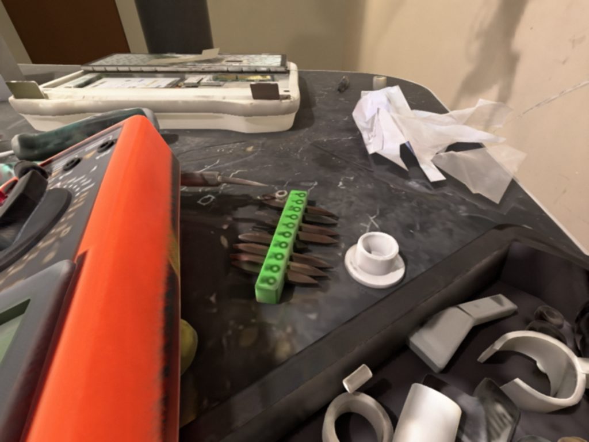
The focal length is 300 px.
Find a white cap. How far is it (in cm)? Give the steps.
Position in the image: (383, 265)
Opposite edges: (364, 234), (382, 288)
Size in pixels = sqrt((382 - 364)**2 + (288 - 234)**2) = 57 px
Actual size ~ 2.9 cm
Distance = focal length * actual size / size in pixels = 300 * 2.9 / 57 = 15.3 cm
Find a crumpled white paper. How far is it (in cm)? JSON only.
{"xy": [484, 174], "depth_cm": 21.5}
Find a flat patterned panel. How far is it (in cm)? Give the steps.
Position in the image: (132, 62)
Opposite edges: (97, 59), (287, 59)
Size in pixels = 287 - 97 = 190 px
Actual size ~ 25.8 cm
Distance = focal length * actual size / size in pixels = 300 * 25.8 / 190 = 40.7 cm
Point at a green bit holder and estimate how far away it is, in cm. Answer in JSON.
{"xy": [261, 249], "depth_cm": 15.9}
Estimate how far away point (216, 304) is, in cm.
14.2
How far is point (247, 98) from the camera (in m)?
0.289
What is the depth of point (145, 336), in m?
0.074
